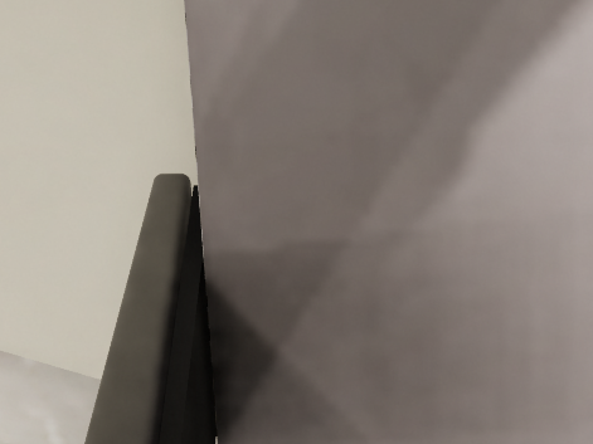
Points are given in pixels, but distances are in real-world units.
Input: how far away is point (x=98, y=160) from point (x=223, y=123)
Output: 8.0 cm.
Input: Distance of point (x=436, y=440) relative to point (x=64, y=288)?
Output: 8.7 cm.
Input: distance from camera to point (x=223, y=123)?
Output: 13.6 cm.
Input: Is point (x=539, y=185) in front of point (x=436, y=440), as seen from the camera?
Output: Yes.
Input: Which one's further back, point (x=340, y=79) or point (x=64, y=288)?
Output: Point (x=64, y=288).
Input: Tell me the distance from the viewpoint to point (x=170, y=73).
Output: 20.3 cm.
